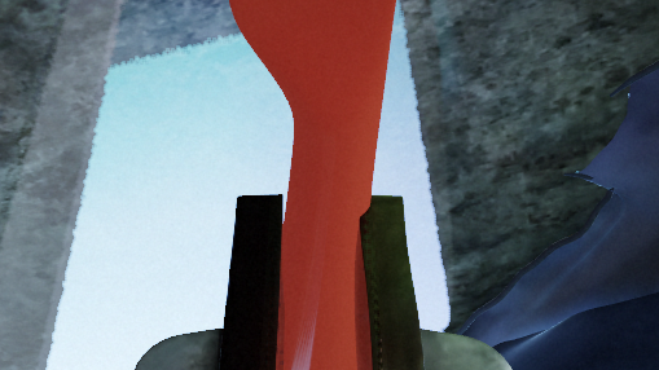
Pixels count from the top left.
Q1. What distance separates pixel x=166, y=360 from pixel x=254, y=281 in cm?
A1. ~1.6 centimetres.

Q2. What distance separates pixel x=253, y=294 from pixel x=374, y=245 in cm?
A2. ~1.9 centimetres.

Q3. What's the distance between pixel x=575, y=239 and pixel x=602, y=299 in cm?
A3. ~3.6 centimetres.

